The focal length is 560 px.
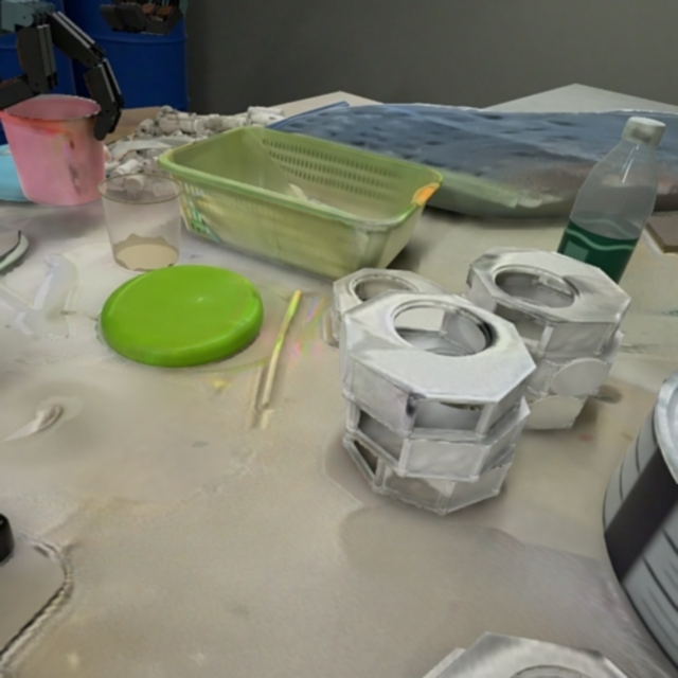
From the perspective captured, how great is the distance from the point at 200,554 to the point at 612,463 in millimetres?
313

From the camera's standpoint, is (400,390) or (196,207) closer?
(400,390)

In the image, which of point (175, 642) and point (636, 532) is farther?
point (636, 532)

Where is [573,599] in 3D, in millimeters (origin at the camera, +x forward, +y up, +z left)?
(335, -156, -141)

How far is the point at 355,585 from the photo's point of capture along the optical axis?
0.326 m

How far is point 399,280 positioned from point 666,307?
33.7cm

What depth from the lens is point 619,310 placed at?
0.418 m

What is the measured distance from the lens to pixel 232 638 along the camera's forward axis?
0.294 metres

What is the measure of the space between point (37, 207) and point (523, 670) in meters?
0.703

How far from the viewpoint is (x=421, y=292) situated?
406 mm

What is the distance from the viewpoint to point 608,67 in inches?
77.11

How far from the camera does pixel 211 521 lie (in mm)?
350

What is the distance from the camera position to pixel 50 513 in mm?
342

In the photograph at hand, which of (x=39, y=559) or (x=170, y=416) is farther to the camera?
(x=170, y=416)

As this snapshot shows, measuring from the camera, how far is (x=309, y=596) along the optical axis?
1.040 feet

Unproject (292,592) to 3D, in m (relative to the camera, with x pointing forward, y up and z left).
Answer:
(0.318, -0.144, 0.026)

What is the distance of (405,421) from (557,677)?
140mm
